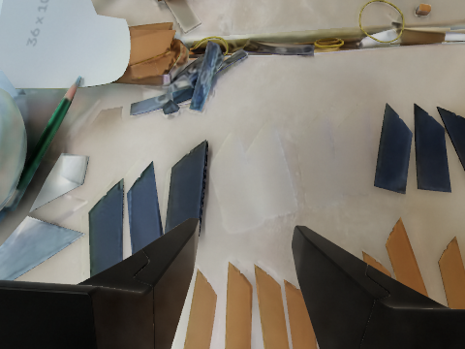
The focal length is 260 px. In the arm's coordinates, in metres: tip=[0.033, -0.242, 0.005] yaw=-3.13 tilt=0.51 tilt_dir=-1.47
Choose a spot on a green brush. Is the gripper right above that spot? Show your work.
Green brush: at (36, 152)
Spot straight below the gripper: (241, 229)
Offset right in the image ~ -0.147 m
Offset up in the image ~ 0.043 m
Image right, in the arm's axes = (cos(yaw), sin(yaw)) = (cos(-3.13), sin(-3.13)) = (-1.000, -0.012)
Image up, in the arm's axes = (-sin(yaw), cos(yaw)) = (0.012, -1.000)
Move = offset right * image right + offset up * image up = -0.147 * (-1.000, -0.012) + 0.043 * (0.012, -1.000) = (0.148, -0.041) m
Target = tip + move = (0.033, -0.242) + (0.148, -0.041) = (0.181, -0.283) m
Distance to move = sqrt(0.148**2 + (-0.041)**2) = 0.154 m
Lined up (within 0.02 m)? 0.154 >= 0.02, so no
